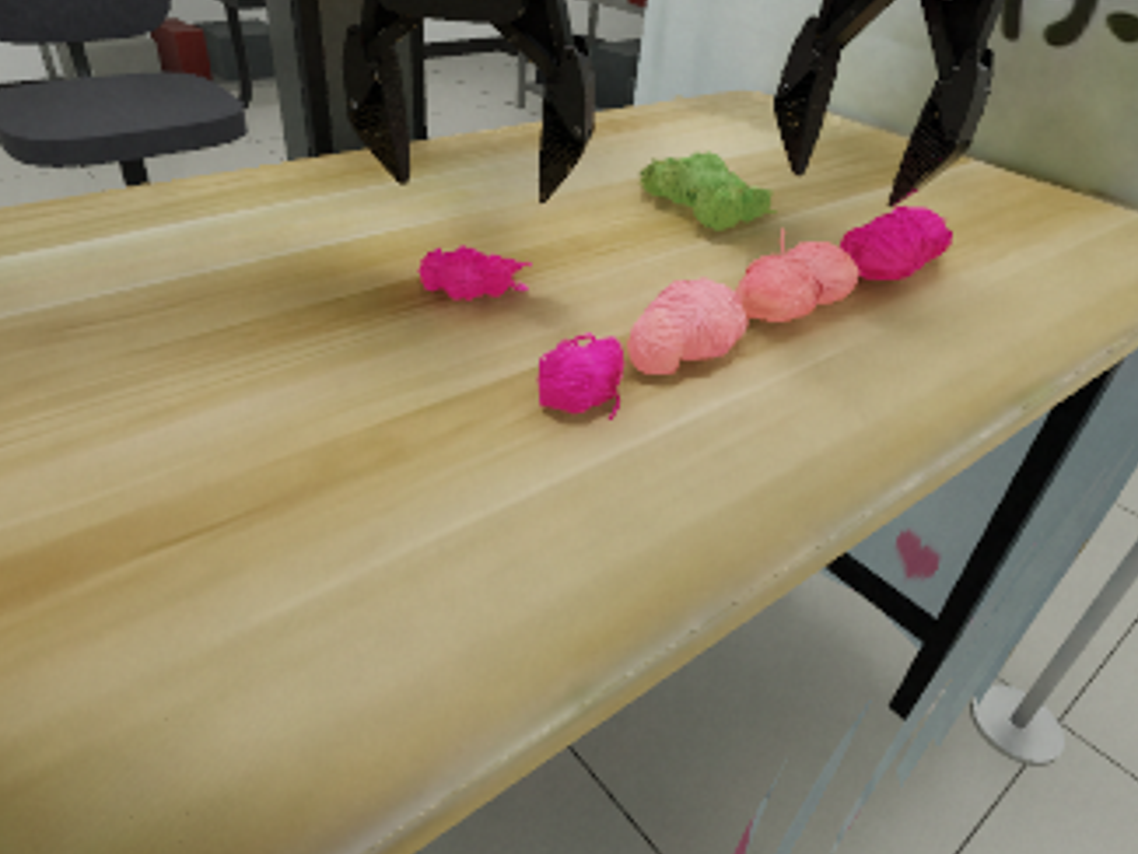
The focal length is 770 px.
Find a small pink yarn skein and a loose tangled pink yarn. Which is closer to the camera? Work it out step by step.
Small pink yarn skein: at (593, 376), depth: about 41.3 cm
Loose tangled pink yarn: at (460, 281), depth: about 52.0 cm
Comparison: 41.3 < 52.0
Closer to the camera: small pink yarn skein
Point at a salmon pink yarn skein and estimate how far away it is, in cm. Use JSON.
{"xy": [691, 327], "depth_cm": 44.5}
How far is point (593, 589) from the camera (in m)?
0.331
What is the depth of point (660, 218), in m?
0.669
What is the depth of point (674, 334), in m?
0.445
